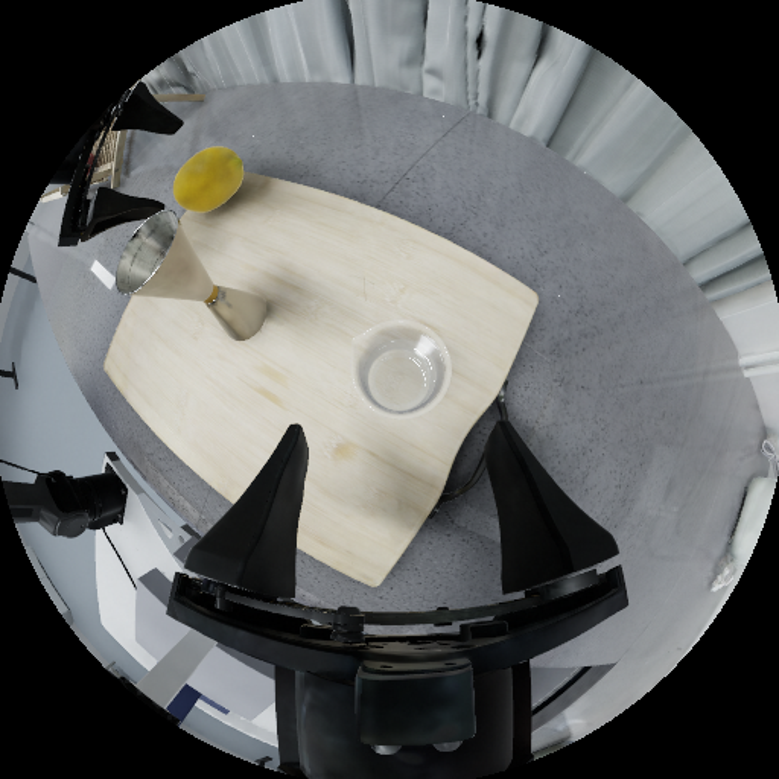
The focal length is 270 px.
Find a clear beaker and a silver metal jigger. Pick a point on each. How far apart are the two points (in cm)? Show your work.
Clear beaker: at (414, 367), depth ≈ 15.8 cm
Silver metal jigger: at (239, 314), depth ≈ 16.8 cm
Difference in the image plane ≈ 12.6 cm
Depth difference = 16.8 - 15.8 = 1.0 cm
Distance = √(difference in the image plane² + depth difference²) = √(12.6² + 1.0²) = 12.6 cm
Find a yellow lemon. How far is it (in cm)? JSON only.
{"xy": [206, 166], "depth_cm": 14.5}
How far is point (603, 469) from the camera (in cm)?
20.2
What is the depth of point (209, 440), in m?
0.188
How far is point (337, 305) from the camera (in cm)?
19.4
